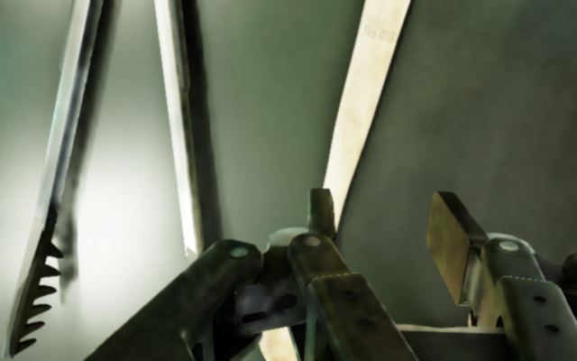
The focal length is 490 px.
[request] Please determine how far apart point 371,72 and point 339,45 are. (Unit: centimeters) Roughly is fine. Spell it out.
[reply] Two centimetres.
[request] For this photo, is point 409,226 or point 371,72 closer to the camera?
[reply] Point 371,72.
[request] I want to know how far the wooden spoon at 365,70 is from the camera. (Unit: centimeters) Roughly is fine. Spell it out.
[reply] Twenty-five centimetres.
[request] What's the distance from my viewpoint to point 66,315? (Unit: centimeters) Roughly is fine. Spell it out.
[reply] Thirty-one centimetres.
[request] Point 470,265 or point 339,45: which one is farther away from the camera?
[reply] Point 339,45.
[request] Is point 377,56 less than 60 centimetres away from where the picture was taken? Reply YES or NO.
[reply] YES.
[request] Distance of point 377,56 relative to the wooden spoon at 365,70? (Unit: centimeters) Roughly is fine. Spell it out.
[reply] One centimetre.
